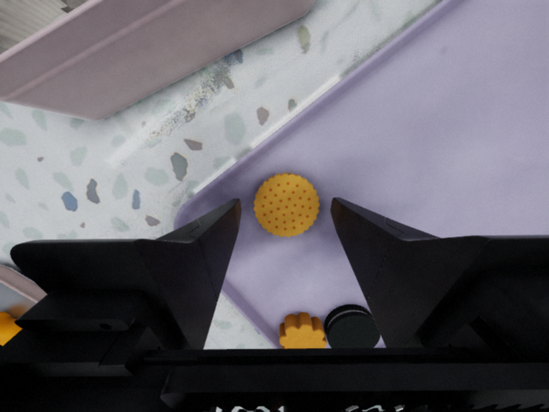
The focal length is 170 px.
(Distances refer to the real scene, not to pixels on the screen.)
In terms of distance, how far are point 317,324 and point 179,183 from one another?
0.165 meters

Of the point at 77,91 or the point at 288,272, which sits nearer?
the point at 77,91

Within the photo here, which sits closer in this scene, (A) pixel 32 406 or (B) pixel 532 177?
(A) pixel 32 406

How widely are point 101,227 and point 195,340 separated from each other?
5.57 inches

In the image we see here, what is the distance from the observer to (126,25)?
2.71 inches

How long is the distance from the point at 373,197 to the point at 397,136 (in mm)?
44

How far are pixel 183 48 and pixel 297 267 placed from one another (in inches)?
6.31

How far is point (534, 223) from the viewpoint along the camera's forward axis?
13.4 cm

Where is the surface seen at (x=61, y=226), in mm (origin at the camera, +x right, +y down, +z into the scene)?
(-175, 17, 140)

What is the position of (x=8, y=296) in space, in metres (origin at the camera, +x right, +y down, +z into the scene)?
(-0.241, 0.082, 0.155)

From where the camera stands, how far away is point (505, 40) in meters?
0.104

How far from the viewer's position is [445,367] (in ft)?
0.089

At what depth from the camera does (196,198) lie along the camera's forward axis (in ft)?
0.396

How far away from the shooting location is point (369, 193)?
12.8 centimetres

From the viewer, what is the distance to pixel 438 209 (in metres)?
0.131

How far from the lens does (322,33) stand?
0.347ft

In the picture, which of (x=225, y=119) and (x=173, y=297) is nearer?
(x=173, y=297)
